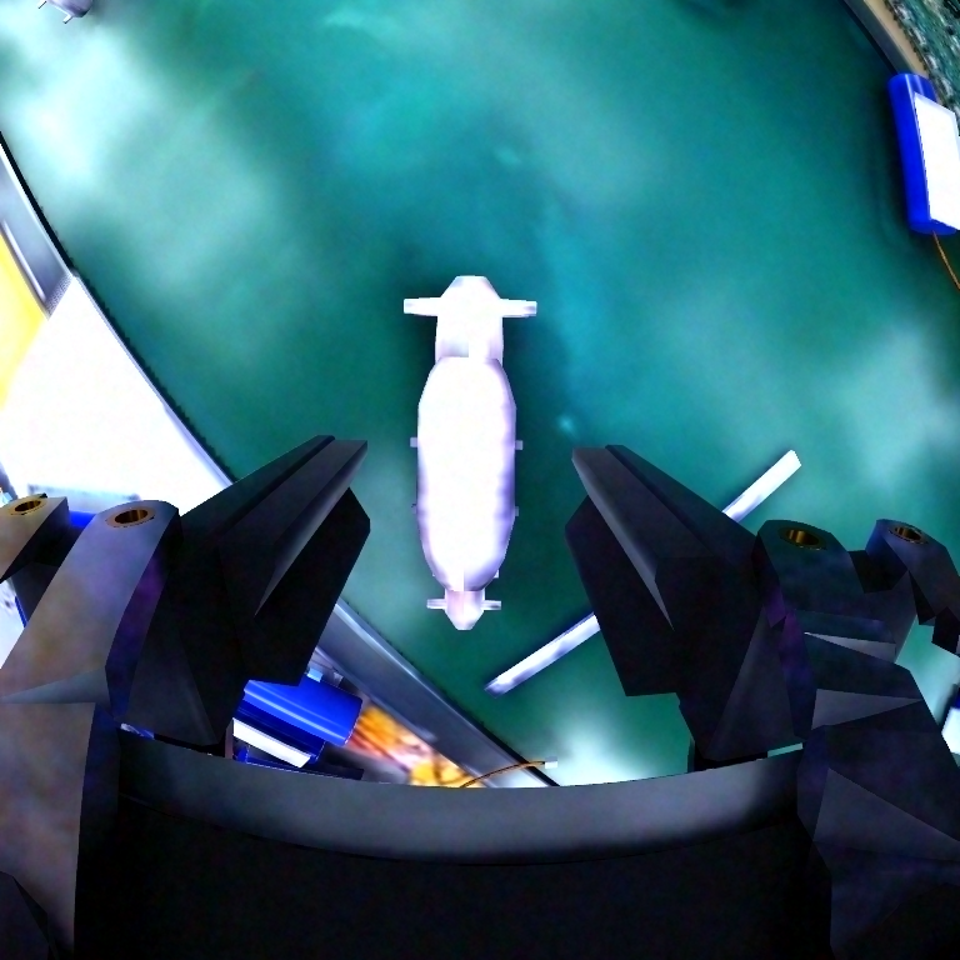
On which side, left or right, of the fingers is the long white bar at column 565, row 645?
right
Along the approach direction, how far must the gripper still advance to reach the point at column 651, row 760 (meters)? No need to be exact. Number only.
0.04
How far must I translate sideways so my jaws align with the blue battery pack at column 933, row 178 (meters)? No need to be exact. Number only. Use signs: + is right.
0.16
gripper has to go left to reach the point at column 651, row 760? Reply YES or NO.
NO.
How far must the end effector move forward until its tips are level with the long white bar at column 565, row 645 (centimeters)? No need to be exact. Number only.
3
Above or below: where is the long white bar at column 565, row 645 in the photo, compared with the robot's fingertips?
Below.
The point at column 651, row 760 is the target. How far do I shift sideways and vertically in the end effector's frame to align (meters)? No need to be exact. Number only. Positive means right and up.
0.08, -0.15
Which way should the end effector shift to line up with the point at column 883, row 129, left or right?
right
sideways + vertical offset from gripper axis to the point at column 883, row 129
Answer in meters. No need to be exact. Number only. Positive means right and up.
0.16, 0.13
